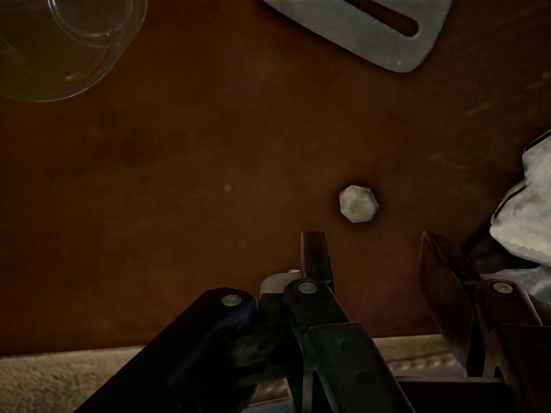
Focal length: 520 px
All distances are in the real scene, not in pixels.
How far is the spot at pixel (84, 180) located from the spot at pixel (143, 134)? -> 3.1 centimetres.
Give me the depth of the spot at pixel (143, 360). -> 9.9 centimetres.
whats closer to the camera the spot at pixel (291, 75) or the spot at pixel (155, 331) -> The spot at pixel (291, 75).
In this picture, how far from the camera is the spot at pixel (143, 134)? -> 20.2 centimetres.
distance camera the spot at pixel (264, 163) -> 20.7 centimetres.
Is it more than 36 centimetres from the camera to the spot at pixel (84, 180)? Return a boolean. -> False
